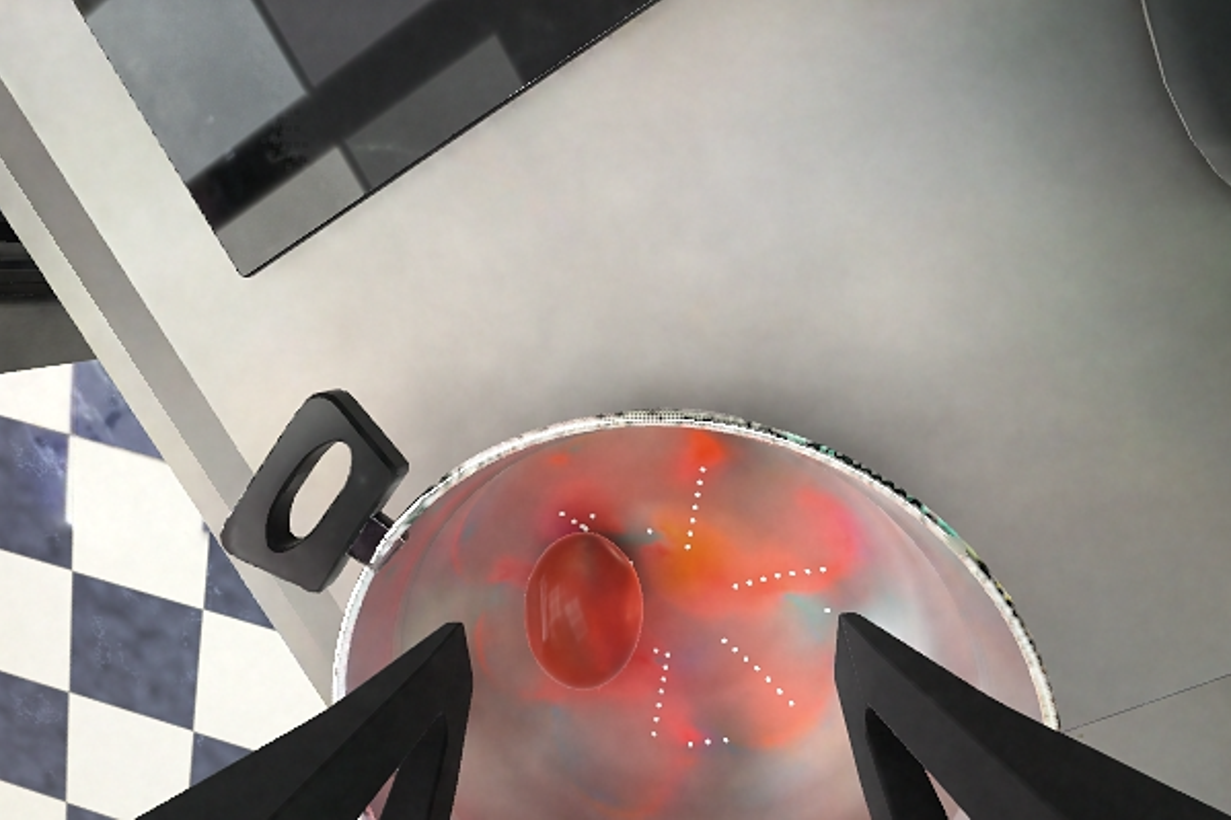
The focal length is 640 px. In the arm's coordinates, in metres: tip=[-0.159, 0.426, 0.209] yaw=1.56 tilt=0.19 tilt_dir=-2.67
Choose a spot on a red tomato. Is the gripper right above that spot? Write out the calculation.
Red tomato: pixel (584, 636)
Spot straight below the gripper: (677, 422)
Offset right in the picture ≈ -0.040 m
Offset up in the picture ≈ -0.082 m
Picture right, in the arm's axes = (cos(yaw), sin(yaw)) = (cos(1.56), sin(1.56)) = (0.011, 1.000)
Picture up, in the arm's axes = (-sin(yaw), cos(yaw)) = (-1.000, 0.011)
Move = offset right × picture right + offset up × picture up = -0.040 × (0.011, 1.000) + (-0.082) × (-1.000, 0.011) = (0.082, -0.041) m
Goal = tip + move = (-0.159, 0.426) + (0.082, -0.041) = (-0.077, 0.385) m
Length of the move = √(0.082² + (-0.041)²) = 0.092 m
Lined up (within 0.02 m)? 0.092 ≥ 0.02, so no
